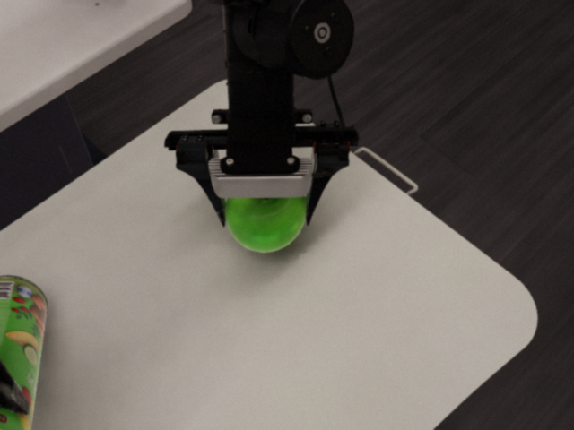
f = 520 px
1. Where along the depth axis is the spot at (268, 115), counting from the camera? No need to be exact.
roughly 43 cm
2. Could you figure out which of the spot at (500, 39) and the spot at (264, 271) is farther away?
the spot at (500, 39)
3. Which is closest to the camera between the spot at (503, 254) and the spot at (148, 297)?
the spot at (148, 297)
